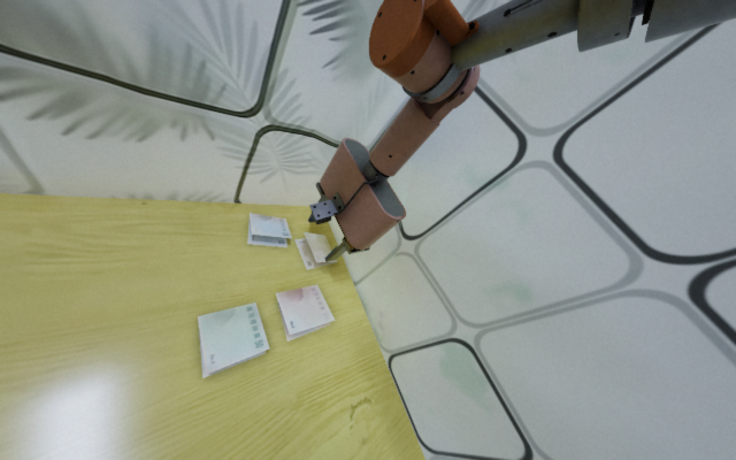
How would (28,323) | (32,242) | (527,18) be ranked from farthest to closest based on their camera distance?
(32,242), (28,323), (527,18)

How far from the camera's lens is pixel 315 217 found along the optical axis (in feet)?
0.99

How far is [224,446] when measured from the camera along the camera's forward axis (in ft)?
0.74

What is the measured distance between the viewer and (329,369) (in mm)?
326

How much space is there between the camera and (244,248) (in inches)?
14.04

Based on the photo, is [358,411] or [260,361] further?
[358,411]

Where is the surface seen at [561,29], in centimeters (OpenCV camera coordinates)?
(11.2, -11.6, 12.3)

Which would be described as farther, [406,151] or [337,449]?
[337,449]

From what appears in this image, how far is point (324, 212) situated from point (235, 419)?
26.6 cm

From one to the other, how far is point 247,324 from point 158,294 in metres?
0.11

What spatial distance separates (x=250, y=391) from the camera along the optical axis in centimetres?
26.2

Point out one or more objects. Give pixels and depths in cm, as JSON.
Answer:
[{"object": "light green banknote", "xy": [230, 340], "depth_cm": 26.8}, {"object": "light blue folded banknote", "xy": [278, 228], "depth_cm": 39.8}, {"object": "beige folded banknote", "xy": [313, 248], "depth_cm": 40.4}, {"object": "pink banknote", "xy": [298, 308], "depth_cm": 33.6}]

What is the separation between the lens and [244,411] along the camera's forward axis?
0.25 meters

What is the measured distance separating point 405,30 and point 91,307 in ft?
1.31

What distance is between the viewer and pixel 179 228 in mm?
320

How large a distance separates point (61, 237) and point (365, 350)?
16.74 inches

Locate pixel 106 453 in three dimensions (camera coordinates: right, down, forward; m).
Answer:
(-0.231, 0.197, 0.187)

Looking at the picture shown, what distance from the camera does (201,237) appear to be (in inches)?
12.97
